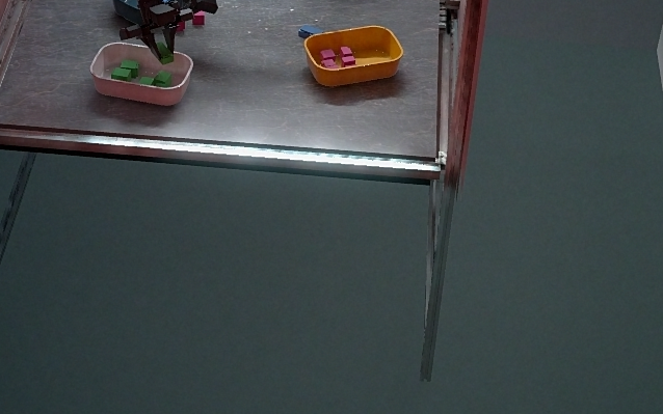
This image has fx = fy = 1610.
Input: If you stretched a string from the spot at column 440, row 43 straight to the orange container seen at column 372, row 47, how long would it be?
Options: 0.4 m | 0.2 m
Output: 0.2 m
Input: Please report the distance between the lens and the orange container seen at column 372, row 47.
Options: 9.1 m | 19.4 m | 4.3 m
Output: 4.3 m
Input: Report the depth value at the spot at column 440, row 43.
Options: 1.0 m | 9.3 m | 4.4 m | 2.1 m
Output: 4.4 m
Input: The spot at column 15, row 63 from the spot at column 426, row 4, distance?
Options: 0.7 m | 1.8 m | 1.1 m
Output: 1.1 m
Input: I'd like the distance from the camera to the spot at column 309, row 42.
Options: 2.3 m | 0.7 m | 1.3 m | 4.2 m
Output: 4.2 m
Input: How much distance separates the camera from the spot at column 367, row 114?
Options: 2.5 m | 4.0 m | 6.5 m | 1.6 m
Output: 4.0 m
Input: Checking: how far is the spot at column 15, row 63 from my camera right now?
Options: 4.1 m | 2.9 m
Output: 4.1 m
